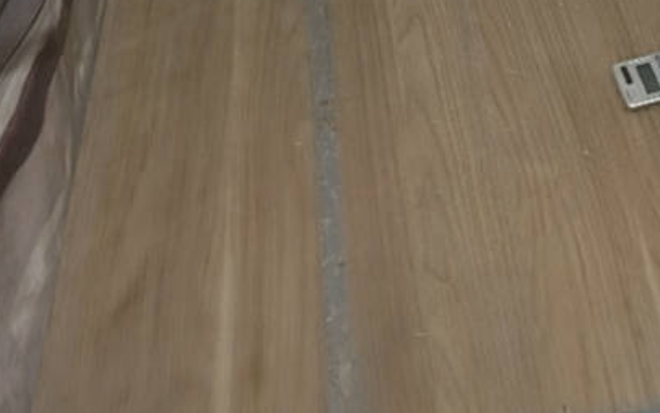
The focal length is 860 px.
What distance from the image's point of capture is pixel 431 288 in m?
0.69

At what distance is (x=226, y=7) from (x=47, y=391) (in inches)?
19.18

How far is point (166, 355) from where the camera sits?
72.5cm

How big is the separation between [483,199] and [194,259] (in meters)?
0.27

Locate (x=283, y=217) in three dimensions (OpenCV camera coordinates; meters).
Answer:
(-0.042, 0.010, 0.784)

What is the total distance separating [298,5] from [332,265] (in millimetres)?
364

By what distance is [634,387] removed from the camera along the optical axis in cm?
58.9

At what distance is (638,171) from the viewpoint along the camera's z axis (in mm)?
702

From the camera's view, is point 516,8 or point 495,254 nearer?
point 495,254

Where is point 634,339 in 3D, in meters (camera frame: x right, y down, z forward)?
(0.221, 0.096, 0.612)

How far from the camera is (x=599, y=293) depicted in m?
0.64

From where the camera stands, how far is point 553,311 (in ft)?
2.12

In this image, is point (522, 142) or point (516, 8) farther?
point (516, 8)

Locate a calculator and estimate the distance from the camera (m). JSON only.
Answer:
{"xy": [642, 82], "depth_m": 0.750}

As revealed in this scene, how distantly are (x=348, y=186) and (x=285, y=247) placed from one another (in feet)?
0.27

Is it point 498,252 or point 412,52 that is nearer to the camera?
point 498,252

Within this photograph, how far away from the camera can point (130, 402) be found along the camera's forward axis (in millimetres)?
706

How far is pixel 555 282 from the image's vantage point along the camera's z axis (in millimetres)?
660
